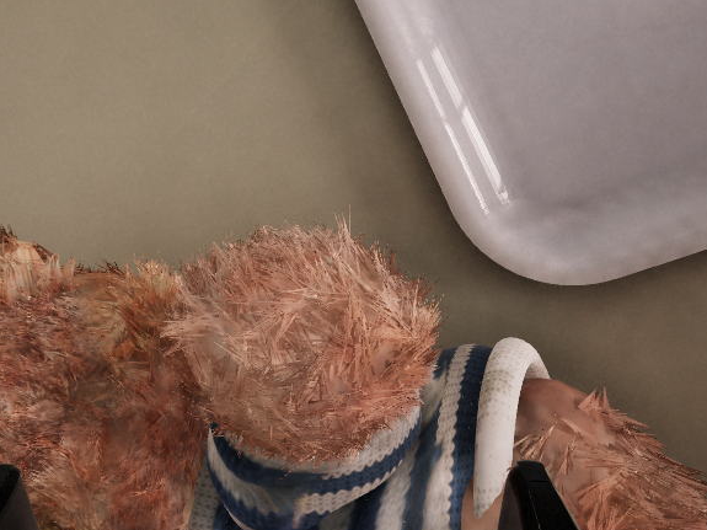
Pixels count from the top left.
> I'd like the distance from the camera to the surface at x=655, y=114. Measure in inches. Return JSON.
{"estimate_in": 8.3}
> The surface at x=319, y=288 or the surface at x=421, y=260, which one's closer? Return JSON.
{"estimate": "surface at x=319, y=288"}
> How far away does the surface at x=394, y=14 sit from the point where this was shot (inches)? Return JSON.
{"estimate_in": 8.3}
